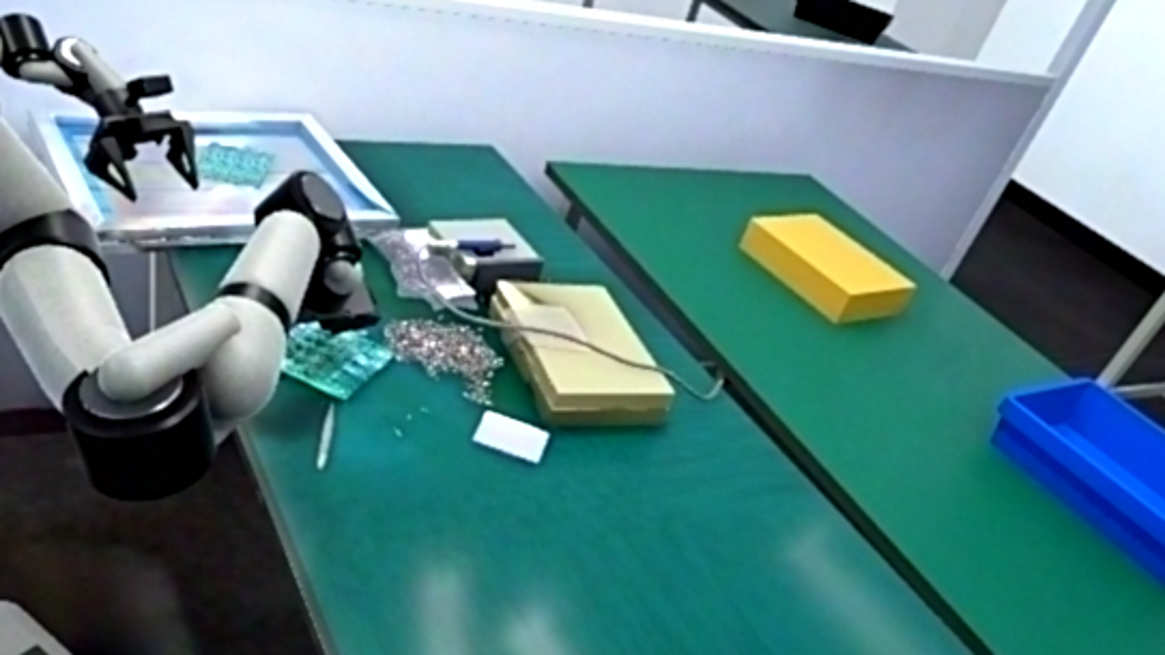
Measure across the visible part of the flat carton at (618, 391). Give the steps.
Actual size ≈ 20.9 cm
Endpoints: (533, 368), (670, 405)
Apparent size = √((670 - 533)² + (405 - 368)²) = 142 px
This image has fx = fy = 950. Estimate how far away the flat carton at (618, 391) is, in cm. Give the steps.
Distance from the camera = focal length · actual size / apparent size = 950 · 20.9 / 142 = 139.8 cm
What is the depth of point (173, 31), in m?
1.719
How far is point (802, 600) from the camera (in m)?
1.201
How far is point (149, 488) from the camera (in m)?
0.621
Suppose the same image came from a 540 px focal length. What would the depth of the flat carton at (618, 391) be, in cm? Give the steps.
Distance from the camera = focal length · actual size / apparent size = 540 · 20.9 / 142 = 79.5 cm
